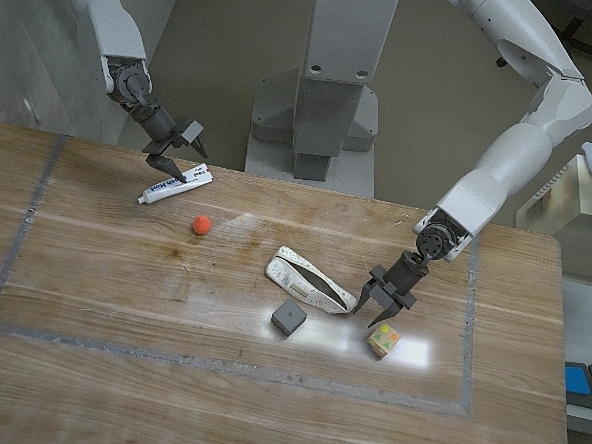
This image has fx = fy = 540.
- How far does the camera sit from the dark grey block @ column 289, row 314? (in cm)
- about 113.9 cm
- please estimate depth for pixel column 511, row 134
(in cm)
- about 106.3 cm
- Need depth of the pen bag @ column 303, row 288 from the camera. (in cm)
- about 118.5 cm
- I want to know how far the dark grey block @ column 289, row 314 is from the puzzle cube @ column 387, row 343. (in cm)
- about 21.4 cm
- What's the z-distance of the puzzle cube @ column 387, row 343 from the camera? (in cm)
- about 113.3 cm
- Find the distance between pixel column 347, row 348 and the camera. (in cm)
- about 117.1 cm
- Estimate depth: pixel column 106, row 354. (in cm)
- about 112.0 cm
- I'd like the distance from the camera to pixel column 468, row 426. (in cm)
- about 112.5 cm
